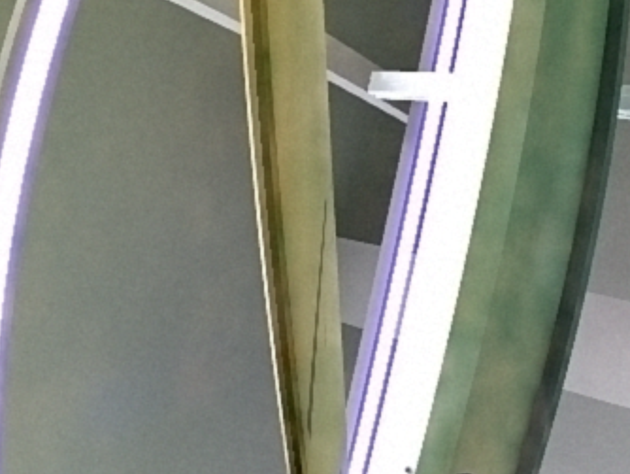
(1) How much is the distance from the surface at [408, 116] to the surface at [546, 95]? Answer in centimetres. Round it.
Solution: 58 cm
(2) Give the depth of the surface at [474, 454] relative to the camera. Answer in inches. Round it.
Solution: About 23 in.
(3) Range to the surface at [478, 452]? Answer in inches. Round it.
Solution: It's roughly 24 in from the lens.
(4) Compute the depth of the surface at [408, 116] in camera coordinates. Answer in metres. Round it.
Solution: Maybe 1.15 m.
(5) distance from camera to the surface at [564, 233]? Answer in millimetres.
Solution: That's 703 mm.
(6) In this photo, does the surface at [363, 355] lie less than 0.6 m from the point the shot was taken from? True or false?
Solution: False
